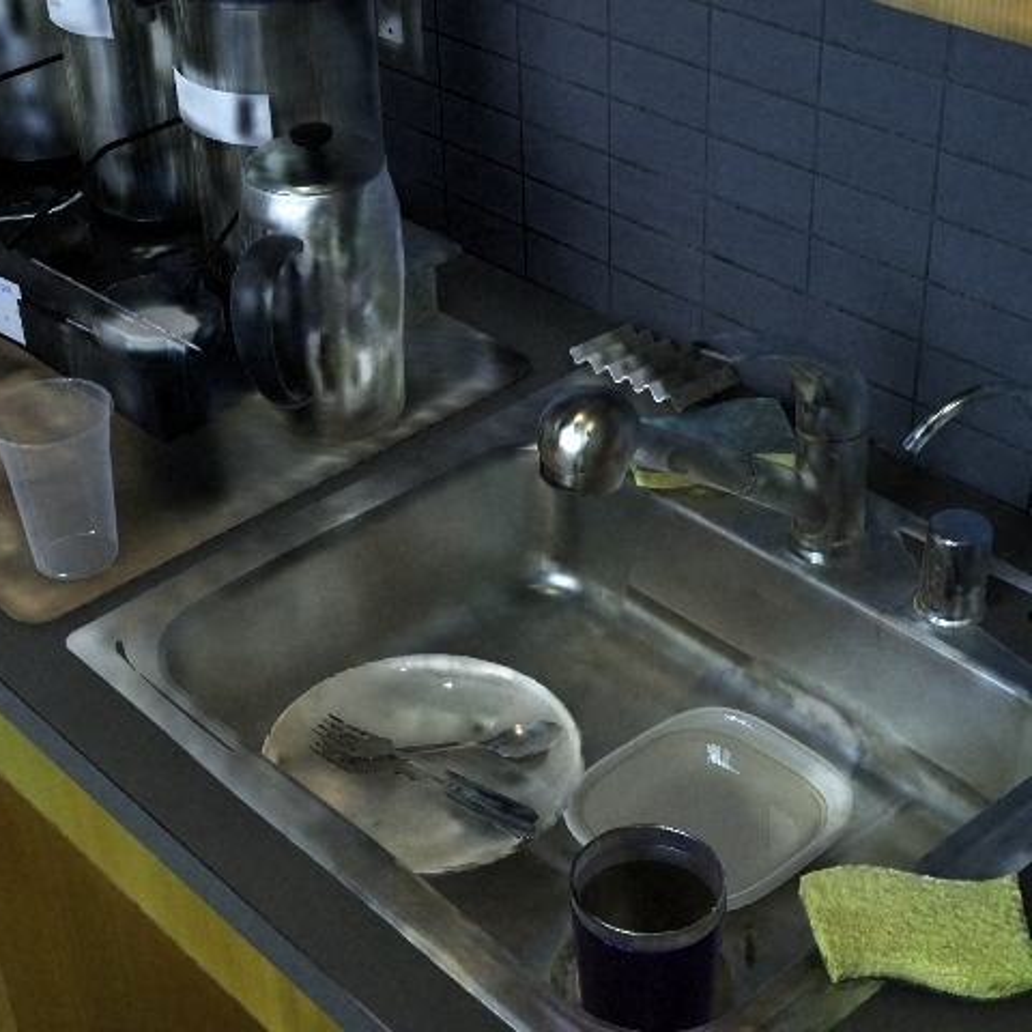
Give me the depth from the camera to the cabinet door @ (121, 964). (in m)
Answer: 1.4 m.
